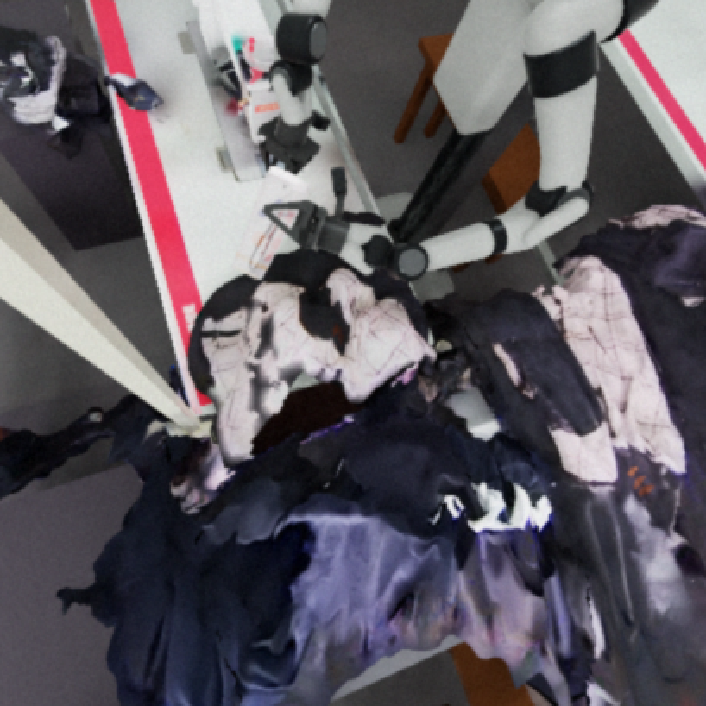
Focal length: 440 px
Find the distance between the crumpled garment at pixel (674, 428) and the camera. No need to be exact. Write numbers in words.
ninety-one centimetres
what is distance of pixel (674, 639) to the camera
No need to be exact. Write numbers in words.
ninety-six centimetres
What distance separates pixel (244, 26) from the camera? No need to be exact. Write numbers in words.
eighty-five centimetres
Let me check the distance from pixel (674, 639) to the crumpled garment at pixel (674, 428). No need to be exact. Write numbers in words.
forty-one centimetres
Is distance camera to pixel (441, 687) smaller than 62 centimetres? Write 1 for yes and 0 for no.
0
